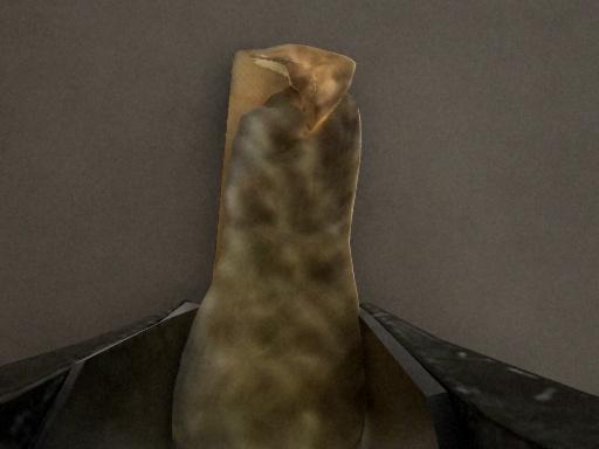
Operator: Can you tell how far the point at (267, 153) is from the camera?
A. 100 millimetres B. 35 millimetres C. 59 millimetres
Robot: A. 100 millimetres
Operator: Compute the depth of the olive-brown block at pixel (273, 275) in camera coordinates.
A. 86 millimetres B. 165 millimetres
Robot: A. 86 millimetres
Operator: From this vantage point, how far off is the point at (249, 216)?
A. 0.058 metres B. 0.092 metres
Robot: B. 0.092 metres
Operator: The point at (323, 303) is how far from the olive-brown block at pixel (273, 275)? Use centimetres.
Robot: 1.3 centimetres.
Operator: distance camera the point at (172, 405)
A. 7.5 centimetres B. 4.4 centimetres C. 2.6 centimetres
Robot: A. 7.5 centimetres
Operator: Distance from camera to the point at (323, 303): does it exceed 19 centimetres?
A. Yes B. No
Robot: B. No
